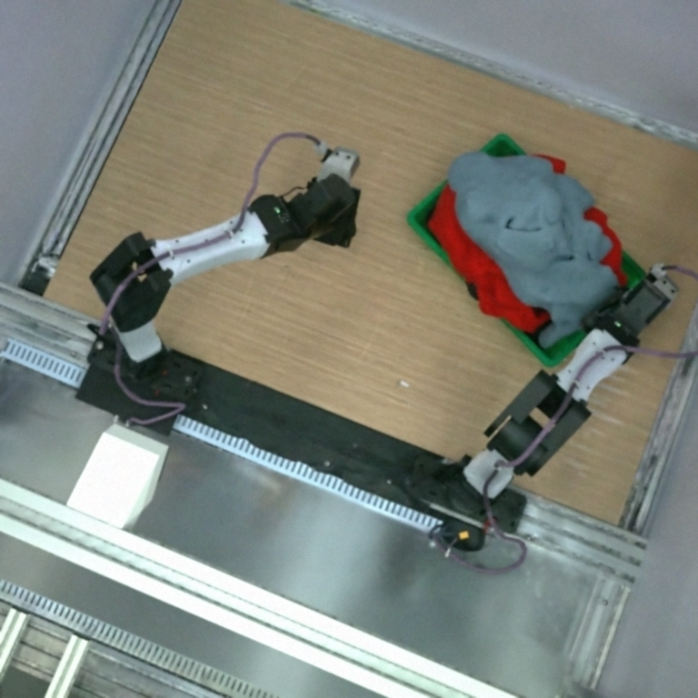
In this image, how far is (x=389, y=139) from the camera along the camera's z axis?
1991 mm

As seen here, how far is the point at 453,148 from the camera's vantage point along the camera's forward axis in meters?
1.984

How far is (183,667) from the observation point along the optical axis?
1.809 meters

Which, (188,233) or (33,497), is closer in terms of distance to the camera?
(33,497)

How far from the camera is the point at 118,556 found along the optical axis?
2.880 ft

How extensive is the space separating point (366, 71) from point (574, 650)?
43.67 inches

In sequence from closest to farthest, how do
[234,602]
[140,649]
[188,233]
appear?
[234,602], [140,649], [188,233]

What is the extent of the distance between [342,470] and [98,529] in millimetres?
1013

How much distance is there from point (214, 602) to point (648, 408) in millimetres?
1196

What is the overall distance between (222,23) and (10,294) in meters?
0.652

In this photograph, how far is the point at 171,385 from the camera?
6.206ft

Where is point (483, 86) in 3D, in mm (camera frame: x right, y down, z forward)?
(252, -492, 2008)

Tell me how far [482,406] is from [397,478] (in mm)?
196

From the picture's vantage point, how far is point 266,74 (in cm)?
202.4

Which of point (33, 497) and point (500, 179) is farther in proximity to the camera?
point (500, 179)

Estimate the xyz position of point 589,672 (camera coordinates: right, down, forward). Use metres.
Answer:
(0.402, 0.540, 1.788)

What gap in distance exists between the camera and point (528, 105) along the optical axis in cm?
199.7

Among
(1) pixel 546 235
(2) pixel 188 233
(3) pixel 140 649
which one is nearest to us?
(1) pixel 546 235

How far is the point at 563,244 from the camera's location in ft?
5.649

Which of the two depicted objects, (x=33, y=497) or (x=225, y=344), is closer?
(x=33, y=497)

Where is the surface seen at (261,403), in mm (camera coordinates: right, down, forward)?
(-155, 97, 1894)

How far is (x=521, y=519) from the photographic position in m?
1.841

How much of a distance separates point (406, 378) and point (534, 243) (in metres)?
0.348
